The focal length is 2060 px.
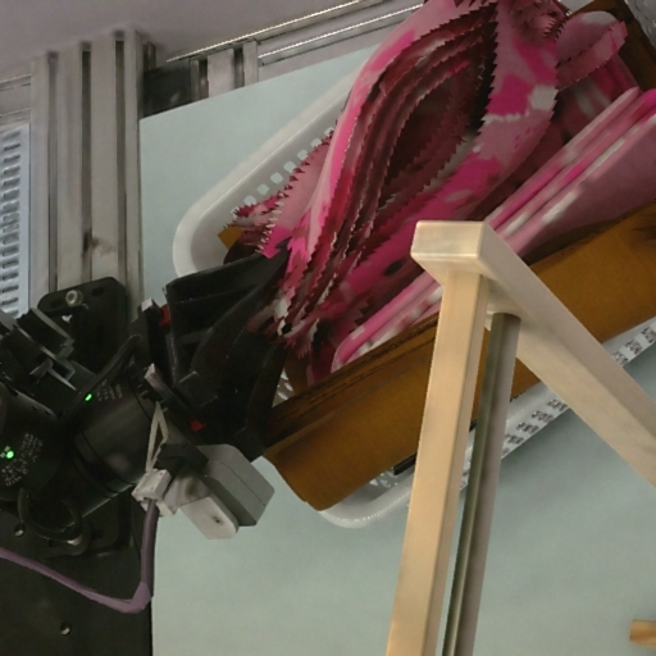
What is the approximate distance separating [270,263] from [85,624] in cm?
34.7

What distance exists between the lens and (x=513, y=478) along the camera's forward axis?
1.278 meters

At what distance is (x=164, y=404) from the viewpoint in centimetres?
109.7

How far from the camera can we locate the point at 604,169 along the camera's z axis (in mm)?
1109

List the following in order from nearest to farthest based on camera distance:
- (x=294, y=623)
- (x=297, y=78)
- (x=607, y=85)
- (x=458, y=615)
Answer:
(x=458, y=615) → (x=607, y=85) → (x=294, y=623) → (x=297, y=78)

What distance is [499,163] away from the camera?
1103mm

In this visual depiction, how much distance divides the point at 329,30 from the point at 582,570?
0.464m

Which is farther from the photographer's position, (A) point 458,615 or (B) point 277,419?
(B) point 277,419

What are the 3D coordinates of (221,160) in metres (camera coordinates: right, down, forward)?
(-0.076, -0.119, 1.473)

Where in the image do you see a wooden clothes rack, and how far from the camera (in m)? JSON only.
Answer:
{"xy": [484, 272], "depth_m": 0.633}

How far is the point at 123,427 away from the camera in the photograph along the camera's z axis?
44.36 inches

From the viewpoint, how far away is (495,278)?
63.6 cm

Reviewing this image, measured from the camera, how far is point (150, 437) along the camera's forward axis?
1088 mm

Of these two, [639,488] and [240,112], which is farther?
[240,112]

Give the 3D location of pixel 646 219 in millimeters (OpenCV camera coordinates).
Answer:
(168, -57, 1090)

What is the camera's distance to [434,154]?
43.64 inches

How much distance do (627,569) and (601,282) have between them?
8.48 inches

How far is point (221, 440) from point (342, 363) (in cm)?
8.8
